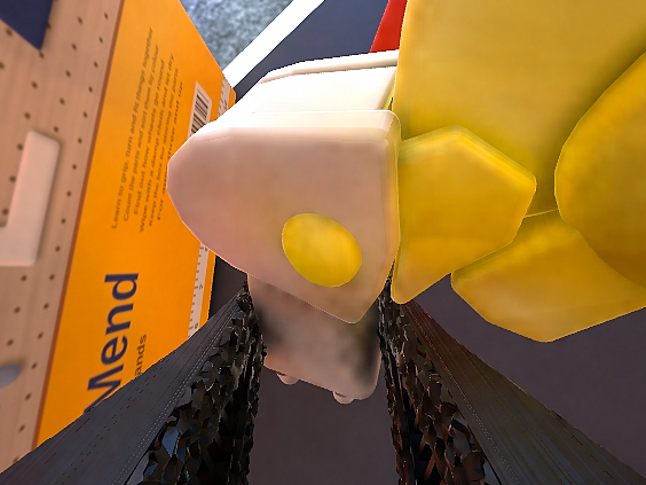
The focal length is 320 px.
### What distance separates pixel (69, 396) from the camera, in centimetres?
14.0 cm

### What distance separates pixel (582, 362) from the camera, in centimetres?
25.9 cm

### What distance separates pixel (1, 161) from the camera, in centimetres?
10.2 cm

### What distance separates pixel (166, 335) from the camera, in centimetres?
21.3 cm

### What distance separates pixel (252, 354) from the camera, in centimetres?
8.6 cm

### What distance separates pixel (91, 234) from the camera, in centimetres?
14.1 cm

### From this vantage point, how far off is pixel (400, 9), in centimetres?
14.2 cm

